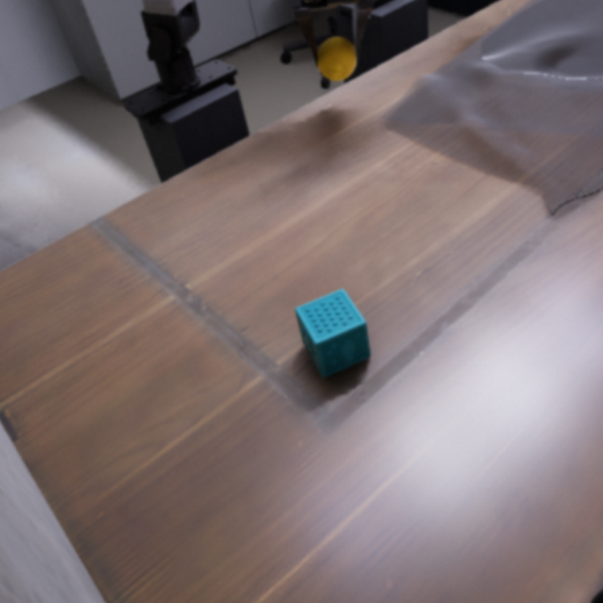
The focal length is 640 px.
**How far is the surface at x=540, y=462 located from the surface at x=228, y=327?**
349 mm

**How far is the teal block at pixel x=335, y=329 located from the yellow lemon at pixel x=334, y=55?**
485 mm

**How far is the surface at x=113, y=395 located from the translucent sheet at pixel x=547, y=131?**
662 mm

